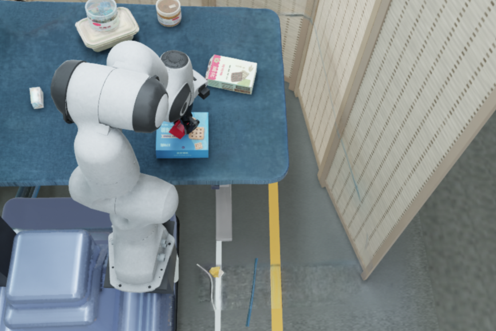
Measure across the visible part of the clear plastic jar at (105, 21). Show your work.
Physical size ≈ 9.6 cm
Edges: (89, 24), (119, 20)
Size in pixels = √((119 - 89)² + (24 - 20)²) = 30 px
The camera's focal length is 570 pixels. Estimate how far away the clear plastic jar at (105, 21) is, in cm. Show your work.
Depth = focal length · physical size / size in pixels = 570 · 9.6 / 30 = 182.4 cm
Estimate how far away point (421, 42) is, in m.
1.50
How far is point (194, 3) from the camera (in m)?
2.62
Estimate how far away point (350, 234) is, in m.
2.45
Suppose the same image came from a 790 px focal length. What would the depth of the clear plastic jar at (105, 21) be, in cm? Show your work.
Depth = focal length · physical size / size in pixels = 790 · 9.6 / 30 = 252.8 cm
